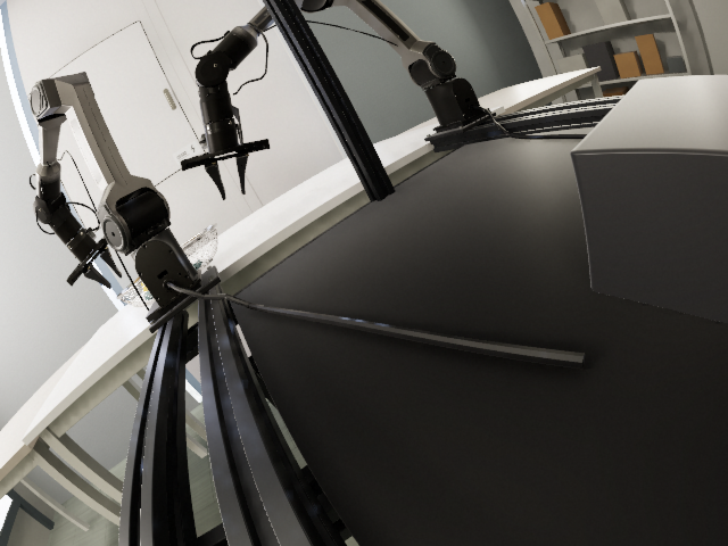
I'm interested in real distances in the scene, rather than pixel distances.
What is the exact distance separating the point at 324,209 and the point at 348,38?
1.71 m

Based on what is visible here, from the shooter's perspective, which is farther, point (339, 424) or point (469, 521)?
point (339, 424)

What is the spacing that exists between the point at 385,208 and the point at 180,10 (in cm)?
185.9

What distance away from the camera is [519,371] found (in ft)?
0.38

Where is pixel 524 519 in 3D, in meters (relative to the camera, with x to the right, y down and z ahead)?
(0.048, 0.073, 0.065)

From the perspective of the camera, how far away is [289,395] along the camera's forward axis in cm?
17.1

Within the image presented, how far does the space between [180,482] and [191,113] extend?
5.580 feet

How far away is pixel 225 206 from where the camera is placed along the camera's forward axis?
4.950 ft

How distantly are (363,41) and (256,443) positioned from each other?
2.18m

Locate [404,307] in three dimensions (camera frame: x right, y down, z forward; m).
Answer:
(0.025, 0.022, 0.195)

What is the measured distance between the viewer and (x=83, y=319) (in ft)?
3.97

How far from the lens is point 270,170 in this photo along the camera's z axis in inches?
62.22

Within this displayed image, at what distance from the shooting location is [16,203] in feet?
2.96

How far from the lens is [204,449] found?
1.20m

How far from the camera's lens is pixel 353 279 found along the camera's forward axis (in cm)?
26.6

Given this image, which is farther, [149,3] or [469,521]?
[149,3]

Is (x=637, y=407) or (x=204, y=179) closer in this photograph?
(x=637, y=407)
